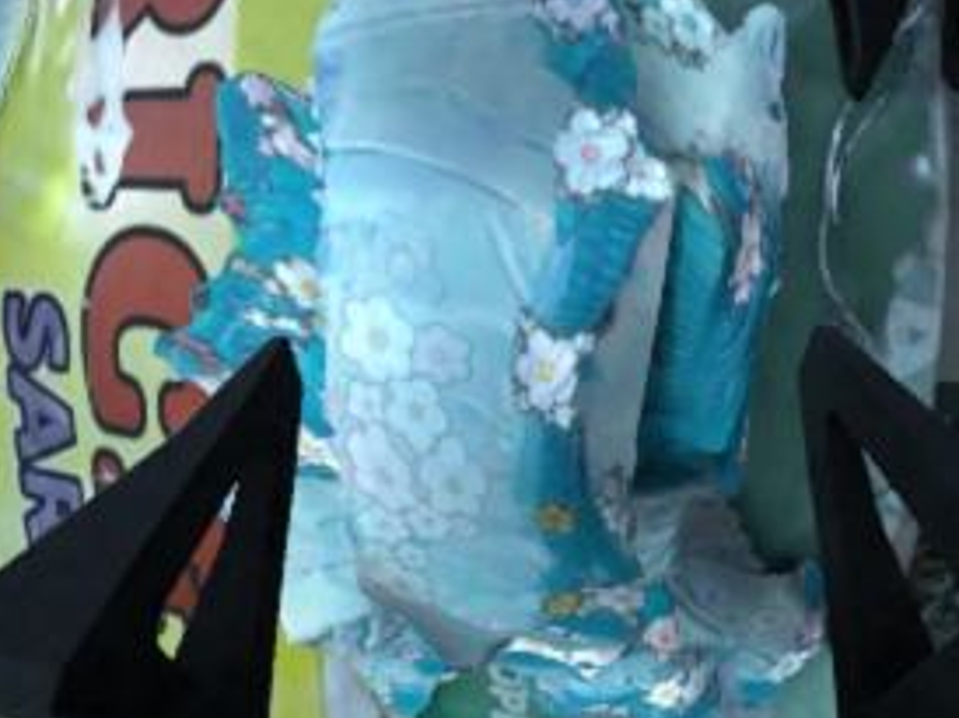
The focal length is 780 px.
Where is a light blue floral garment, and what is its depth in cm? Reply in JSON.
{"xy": [477, 162], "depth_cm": 20.1}
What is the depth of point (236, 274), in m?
0.276
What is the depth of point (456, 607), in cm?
24.1
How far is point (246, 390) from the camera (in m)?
0.108
